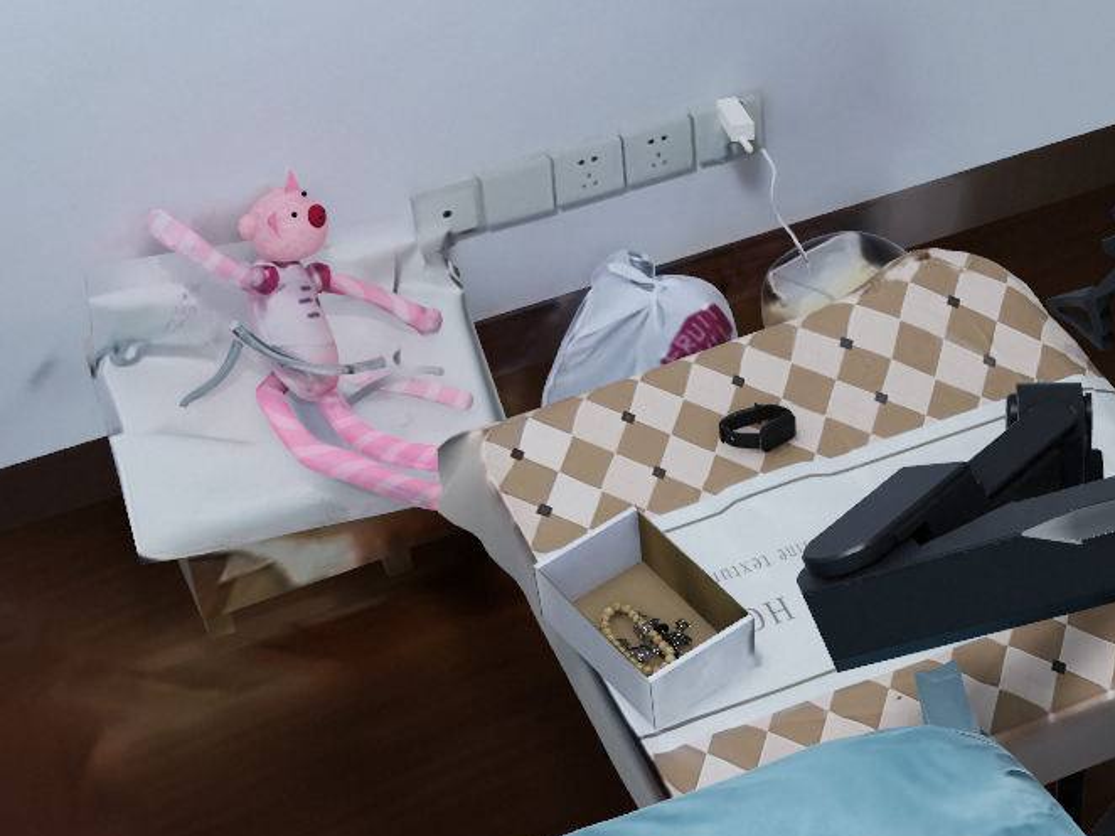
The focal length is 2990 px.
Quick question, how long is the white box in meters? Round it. 0.2 metres.
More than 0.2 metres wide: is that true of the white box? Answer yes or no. No.
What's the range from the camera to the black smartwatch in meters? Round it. 3.0 metres.
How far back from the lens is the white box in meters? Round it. 2.9 metres.
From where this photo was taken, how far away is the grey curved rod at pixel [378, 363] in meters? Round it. 3.3 metres.
